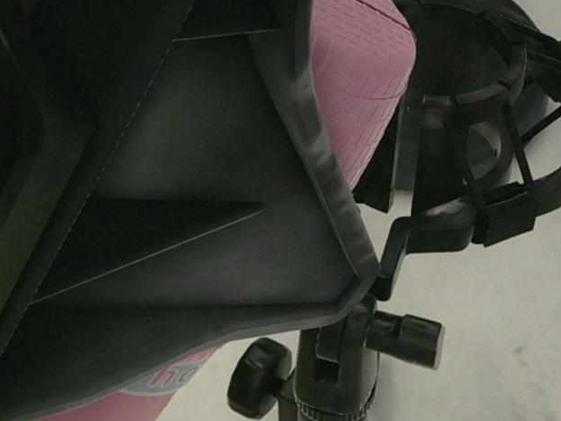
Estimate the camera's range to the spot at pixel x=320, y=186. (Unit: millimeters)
Approx. 229 millimetres.
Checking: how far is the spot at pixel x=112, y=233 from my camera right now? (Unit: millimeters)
Approx. 210 millimetres.
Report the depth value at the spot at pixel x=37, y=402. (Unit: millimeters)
Approx. 211 millimetres.
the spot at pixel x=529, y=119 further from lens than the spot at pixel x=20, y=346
Yes.
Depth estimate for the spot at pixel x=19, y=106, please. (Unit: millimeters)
Approx. 178 millimetres.
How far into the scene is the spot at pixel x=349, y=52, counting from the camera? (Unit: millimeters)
Approx. 236 millimetres.
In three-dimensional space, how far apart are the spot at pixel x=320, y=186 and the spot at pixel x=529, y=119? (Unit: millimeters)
Approx. 457 millimetres.
